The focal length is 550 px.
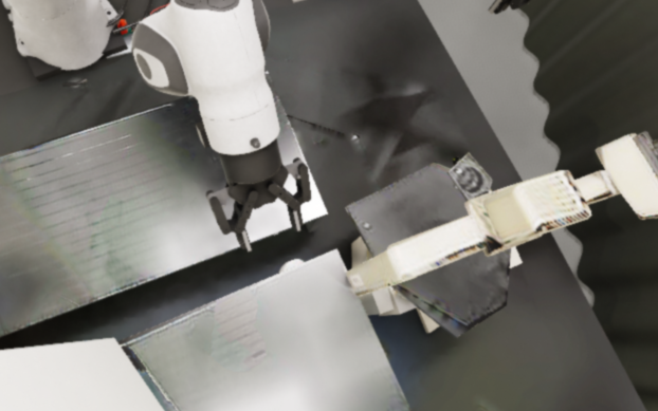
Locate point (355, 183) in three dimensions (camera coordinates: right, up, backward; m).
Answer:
(0.051, 0.042, -1.044)

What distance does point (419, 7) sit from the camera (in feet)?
3.76

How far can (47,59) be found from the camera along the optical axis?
983mm

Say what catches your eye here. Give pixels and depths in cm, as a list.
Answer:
- beige microscope [454,229]: 63.9 cm

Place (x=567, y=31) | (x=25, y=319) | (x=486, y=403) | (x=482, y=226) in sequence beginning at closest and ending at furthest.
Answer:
(x=482, y=226) → (x=25, y=319) → (x=486, y=403) → (x=567, y=31)

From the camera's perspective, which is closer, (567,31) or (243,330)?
(243,330)

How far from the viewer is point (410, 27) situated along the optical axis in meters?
1.13

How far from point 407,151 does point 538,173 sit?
1.01m

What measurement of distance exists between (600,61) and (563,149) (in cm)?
33.0

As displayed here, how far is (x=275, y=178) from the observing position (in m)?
0.72

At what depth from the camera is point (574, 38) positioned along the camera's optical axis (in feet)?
5.73

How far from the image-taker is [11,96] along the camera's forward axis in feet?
3.25

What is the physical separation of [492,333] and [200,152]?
0.62m

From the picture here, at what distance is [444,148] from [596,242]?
958 millimetres

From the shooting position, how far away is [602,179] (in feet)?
2.73

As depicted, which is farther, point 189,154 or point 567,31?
point 567,31

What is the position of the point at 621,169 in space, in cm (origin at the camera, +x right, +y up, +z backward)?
(43.6, 5.3, -82.7)

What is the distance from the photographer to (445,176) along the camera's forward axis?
0.86 m
